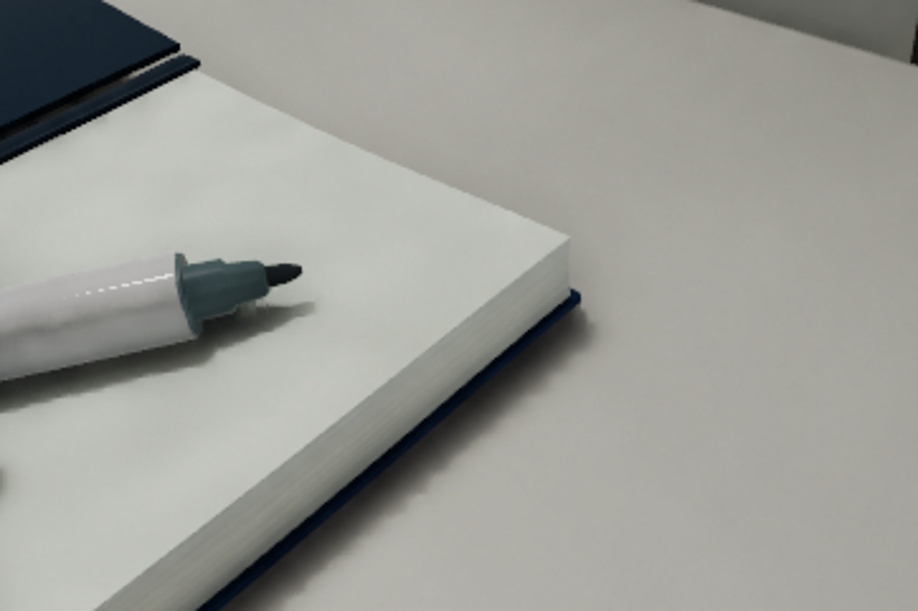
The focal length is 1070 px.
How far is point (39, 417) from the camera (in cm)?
19.4
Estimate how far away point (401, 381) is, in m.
0.197
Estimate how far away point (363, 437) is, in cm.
19.5
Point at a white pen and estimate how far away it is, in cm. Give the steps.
Pixel: (158, 290)
Endpoints: (89, 268), (108, 357)
Apparent span = sqrt((108 - 89)**2 + (357 - 268)**2) = 91 px
Actual span ~ 1.7 cm
Depth = focal length * actual span / apparent span = 1070 * 1.7 / 91 = 20.0 cm
